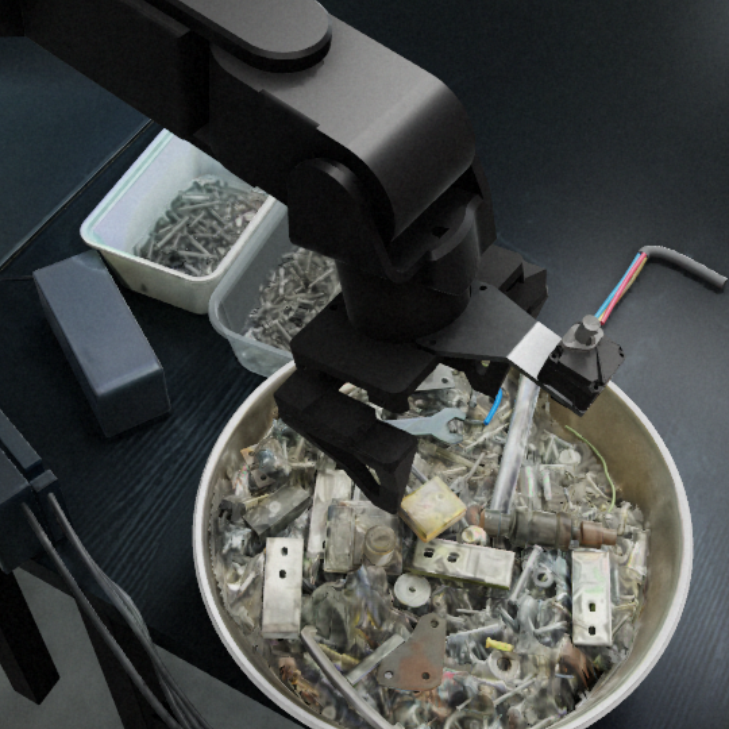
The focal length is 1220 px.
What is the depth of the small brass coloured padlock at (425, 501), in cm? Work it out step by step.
Physical size ≈ 3.2 cm
Edge pixels: (404, 520), (445, 484)
Size in pixels = sqrt((445 - 404)^2 + (520 - 484)^2) = 55 px
Distance from the camera = focal length * physical size / size in pixels = 1220 * 3.2 / 55 = 71.0 cm
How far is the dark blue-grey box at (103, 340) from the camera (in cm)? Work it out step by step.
Physical size ≈ 13.4 cm
Edge pixels: (63, 260), (144, 422)
Size in pixels = sqrt((144 - 63)^2 + (422 - 260)^2) = 181 px
Distance from the camera = focal length * physical size / size in pixels = 1220 * 13.4 / 181 = 90.3 cm
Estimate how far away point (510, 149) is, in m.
1.035
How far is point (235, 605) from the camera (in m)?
0.661
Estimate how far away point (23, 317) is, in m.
0.906
